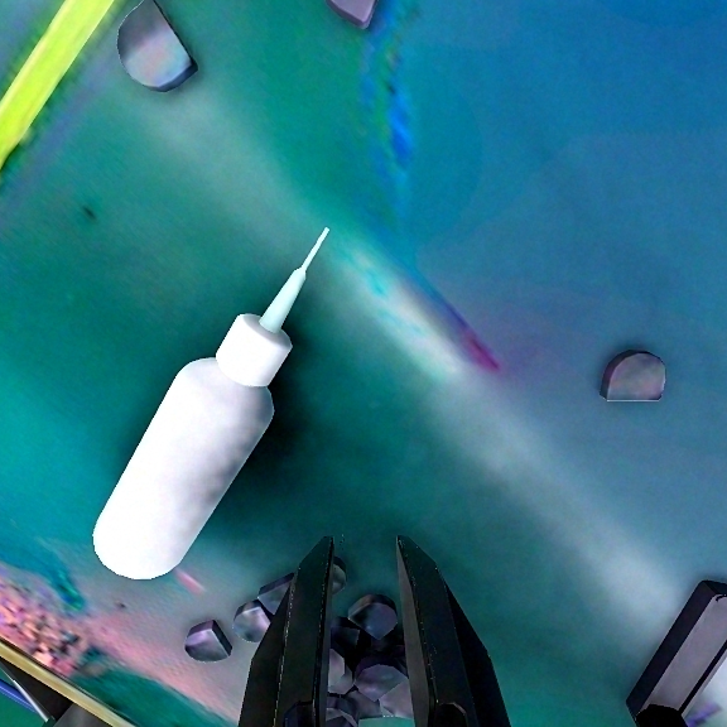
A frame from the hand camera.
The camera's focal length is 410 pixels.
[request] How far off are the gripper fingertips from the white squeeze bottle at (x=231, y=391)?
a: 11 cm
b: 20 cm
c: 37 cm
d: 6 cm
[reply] d
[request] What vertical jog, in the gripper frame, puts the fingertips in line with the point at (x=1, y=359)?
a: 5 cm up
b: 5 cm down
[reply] a
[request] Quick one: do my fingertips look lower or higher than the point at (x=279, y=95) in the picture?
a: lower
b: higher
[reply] a
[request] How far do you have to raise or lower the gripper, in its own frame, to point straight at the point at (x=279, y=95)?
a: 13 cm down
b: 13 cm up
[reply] b
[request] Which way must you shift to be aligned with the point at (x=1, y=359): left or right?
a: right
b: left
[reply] b
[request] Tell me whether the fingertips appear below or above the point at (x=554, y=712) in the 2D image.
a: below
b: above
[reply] b
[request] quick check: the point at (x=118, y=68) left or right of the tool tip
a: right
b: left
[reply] b
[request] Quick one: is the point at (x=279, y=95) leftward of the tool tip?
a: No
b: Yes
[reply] b
